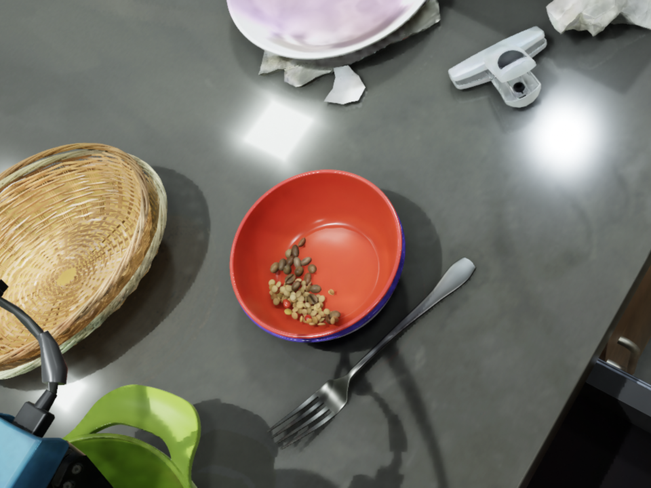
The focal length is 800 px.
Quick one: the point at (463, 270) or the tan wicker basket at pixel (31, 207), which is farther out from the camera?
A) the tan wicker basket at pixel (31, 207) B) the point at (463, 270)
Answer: A)
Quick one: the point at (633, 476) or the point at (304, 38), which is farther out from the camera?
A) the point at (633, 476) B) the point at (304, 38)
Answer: B)
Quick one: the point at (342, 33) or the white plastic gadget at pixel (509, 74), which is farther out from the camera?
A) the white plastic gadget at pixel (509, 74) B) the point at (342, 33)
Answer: B)
